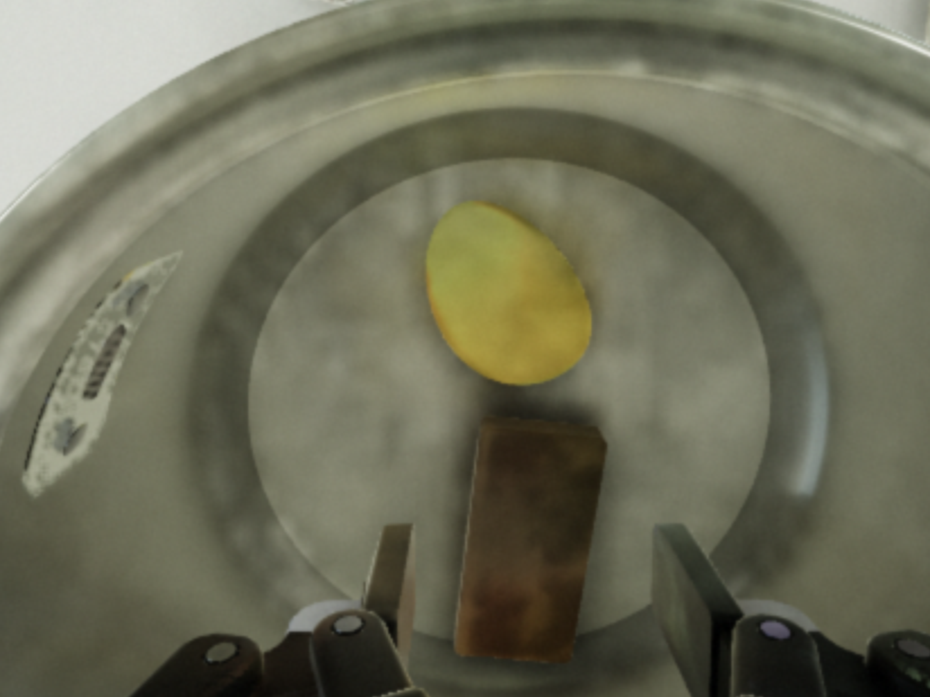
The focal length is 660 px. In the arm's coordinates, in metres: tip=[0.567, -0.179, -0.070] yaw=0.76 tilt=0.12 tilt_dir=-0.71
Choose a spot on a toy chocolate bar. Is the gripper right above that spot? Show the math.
Toy chocolate bar: at (529, 515)
Where the gripper would land: (524, 517)
Error right in the image ≈ 0.001 m
Error up in the image ≈ 0.001 m
Image right, in the arm's axes = (cos(yaw), sin(yaw)) = (cos(0.76), sin(0.76)) = (0.725, 0.689)
Image up, in the arm's axes = (-sin(yaw), cos(yaw)) = (-0.689, 0.725)
Move = error right × image right + error up × image up = 0.001 × (0.725, 0.689) + 0.001 × (-0.689, 0.725) = (0.000, 0.001) m
Target = tip + move = (0.567, -0.179) + (0.000, 0.001) = (0.567, -0.178) m
Distance to move = √(0.000² + 0.001²) = 0.001 m
Lined up (within 0.02 m)? 0.001 < 0.02, so yes
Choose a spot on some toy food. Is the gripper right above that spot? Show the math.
Toy food: at (486, 267)
Where the gripper would land: (524, 517)
Error right in the image ≈ -0.010 m
Error up in the image ≈ 0.065 m
Image right, in the arm's axes = (cos(yaw), sin(yaw)) = (cos(0.76), sin(0.76)) = (0.725, 0.689)
Image up, in the arm's axes = (-sin(yaw), cos(yaw)) = (-0.689, 0.725)
Move = error right × image right + error up × image up = -0.010 × (0.725, 0.689) + 0.065 × (-0.689, 0.725) = (-0.052, 0.040) m
Target = tip + move = (0.567, -0.179) + (-0.052, 0.040) = (0.515, -0.139) m
Distance to move = √((-0.052)² + 0.040²) = 0.066 m
Lined up (within 0.02 m)? 0.066 ≥ 0.02, so no
